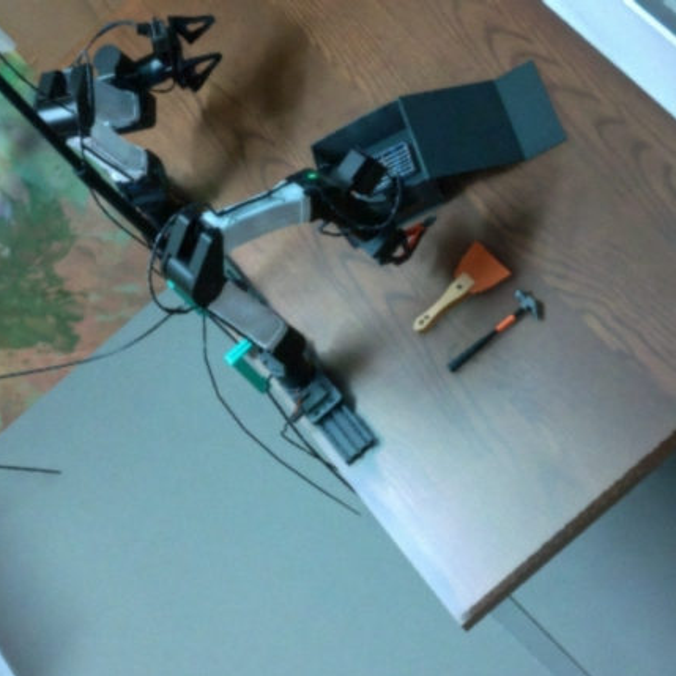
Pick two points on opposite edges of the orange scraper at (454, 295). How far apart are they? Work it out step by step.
True span ≈ 18.3 cm
Opposite edges: (417, 333), (493, 257)
Span in pixels = √((493 − 417)² + (333 − 257)²) = 107 px
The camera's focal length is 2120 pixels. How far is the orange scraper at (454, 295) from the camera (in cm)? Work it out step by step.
Depth = focal length × true span ÷ span in pixels = 2120 × 18.3 ÷ 107 = 362.6 cm
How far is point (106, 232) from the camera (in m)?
4.74
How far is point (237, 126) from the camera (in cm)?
401.7
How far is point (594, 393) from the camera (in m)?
3.41
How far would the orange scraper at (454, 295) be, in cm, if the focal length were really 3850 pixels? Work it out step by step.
Depth = focal length × true span ÷ span in pixels = 3850 × 18.3 ÷ 107 = 658.5 cm
